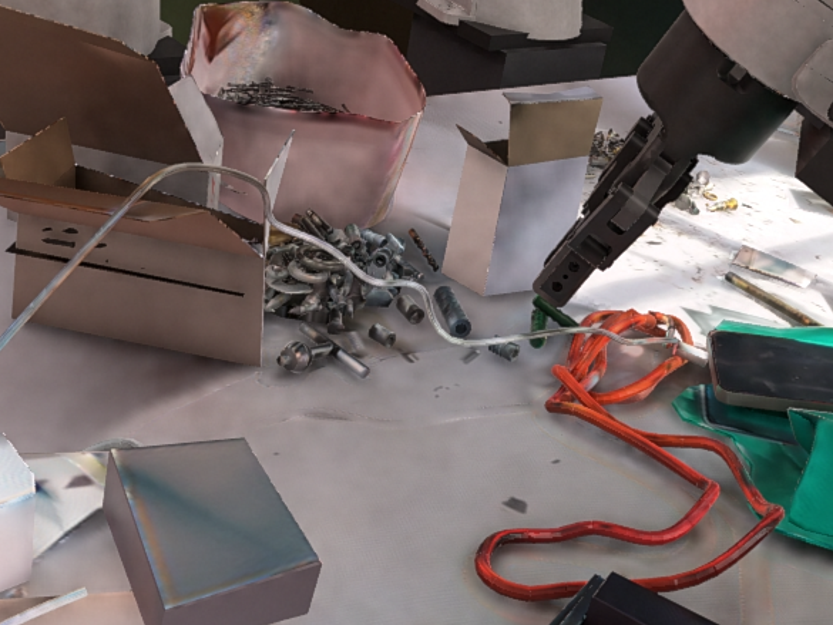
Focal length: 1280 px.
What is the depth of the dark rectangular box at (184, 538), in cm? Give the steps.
Physical size ≈ 5.9 cm
Edges: (119, 556), (288, 510)
Size in the image = sqrt((288 - 119)^2 + (556 - 510)^2) = 175 px
Depth = focal length * physical size / size in the image = 1280 * 5.9 / 175 = 43.2 cm
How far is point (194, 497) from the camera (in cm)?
43.4
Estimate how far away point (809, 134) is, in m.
0.658
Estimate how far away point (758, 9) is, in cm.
59.4
